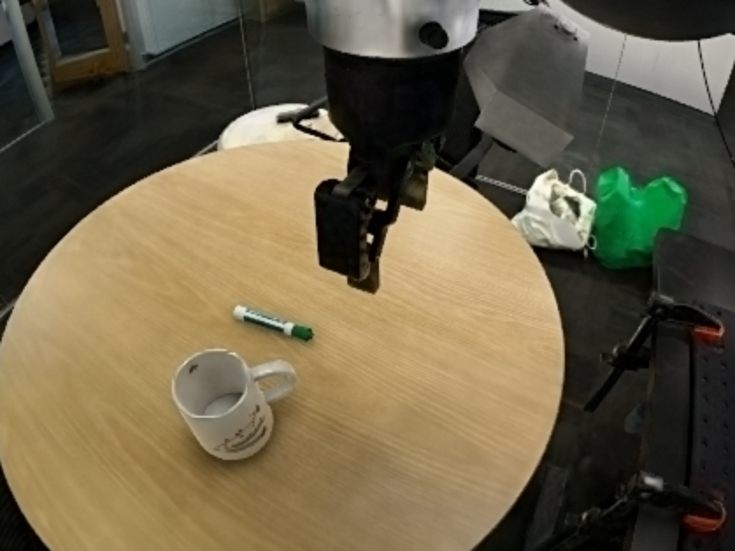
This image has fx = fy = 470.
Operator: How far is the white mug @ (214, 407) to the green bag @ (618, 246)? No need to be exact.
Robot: Straight line: 162 centimeters.
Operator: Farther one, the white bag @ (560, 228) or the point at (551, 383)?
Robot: I'd go with the white bag @ (560, 228).
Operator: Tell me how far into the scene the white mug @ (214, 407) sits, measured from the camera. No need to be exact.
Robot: The white mug @ (214, 407) sits about 55 centimeters away.
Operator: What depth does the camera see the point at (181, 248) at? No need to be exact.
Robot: Somewhere near 76 centimeters.
